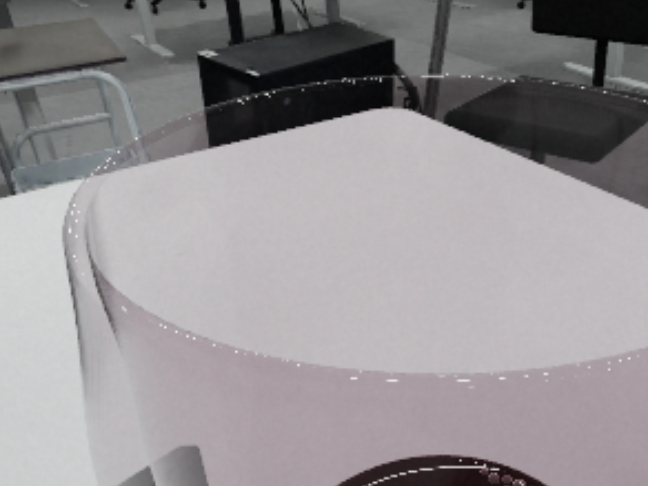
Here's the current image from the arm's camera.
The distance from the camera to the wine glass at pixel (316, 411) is 4.5 cm.
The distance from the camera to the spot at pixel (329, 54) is 183.2 cm.
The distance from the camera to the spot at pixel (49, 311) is 46.5 cm.
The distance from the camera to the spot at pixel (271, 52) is 184.2 cm.
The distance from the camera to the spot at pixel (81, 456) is 34.5 cm.
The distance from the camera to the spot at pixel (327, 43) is 191.4 cm.
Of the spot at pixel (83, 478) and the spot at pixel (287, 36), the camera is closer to the spot at pixel (83, 478).
